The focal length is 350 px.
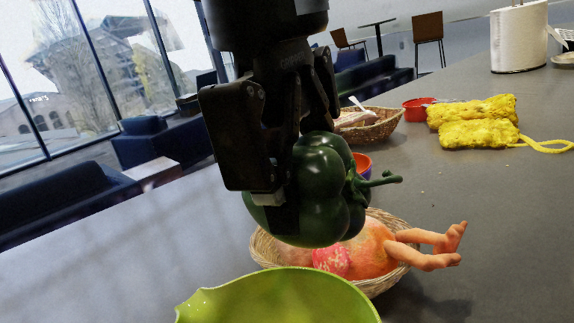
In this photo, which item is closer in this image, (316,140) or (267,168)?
(267,168)

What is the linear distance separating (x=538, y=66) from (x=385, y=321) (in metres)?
1.218

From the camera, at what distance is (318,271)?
13.31 inches

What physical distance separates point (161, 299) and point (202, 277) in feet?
0.208

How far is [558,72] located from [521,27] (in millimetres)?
188

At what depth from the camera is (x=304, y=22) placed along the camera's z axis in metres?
0.188

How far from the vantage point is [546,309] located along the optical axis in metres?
0.346

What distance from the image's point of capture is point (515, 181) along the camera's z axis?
0.576 meters

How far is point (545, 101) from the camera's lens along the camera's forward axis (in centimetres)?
89.2

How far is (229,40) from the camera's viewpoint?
0.191 metres

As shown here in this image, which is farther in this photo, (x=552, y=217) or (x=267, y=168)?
(x=552, y=217)

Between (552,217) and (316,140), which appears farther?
(552,217)

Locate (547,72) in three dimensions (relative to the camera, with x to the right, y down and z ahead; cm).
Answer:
(85.1, -29.2, 114.0)

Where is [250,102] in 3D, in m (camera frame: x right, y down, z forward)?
(-0.018, -0.028, 0.169)

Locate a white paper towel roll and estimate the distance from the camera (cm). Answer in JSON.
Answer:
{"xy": [527, 34], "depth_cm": 115.6}

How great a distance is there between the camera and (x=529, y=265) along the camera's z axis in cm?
40.3

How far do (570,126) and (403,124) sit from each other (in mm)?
367

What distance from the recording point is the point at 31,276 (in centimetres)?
65.0
